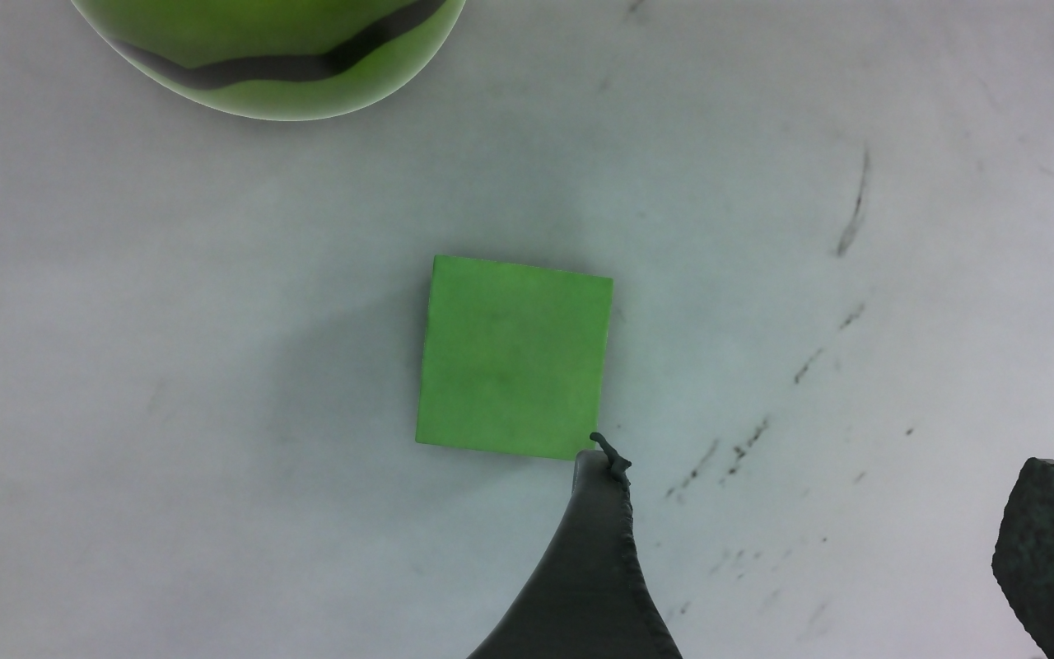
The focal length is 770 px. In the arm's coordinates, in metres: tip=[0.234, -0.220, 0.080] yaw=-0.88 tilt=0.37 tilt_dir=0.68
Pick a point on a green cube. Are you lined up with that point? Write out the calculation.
Green cube: pixel (533, 367)
Where the gripper would land: (710, 441)
Gap right in the picture ≈ -0.041 m
Gap up in the picture ≈ 0.017 m
Picture right, in the arm's axes = (cos(yaw), sin(yaw)) = (cos(-0.88), sin(-0.88)) = (0.637, -0.771)
Picture up, in the arm's axes = (-sin(yaw), cos(yaw)) = (0.771, 0.637)
Move = gap right × picture right + gap up × picture up = -0.041 × (0.637, -0.771) + 0.017 × (0.771, 0.637) = (-0.013, 0.042) m
Goal = tip + move = (0.234, -0.220) + (-0.013, 0.042) = (0.221, -0.178) m
Length of the move = √((-0.013)² + 0.042²) = 0.044 m
Lined up (within 0.02 m)? 0.044 ≥ 0.02, so no
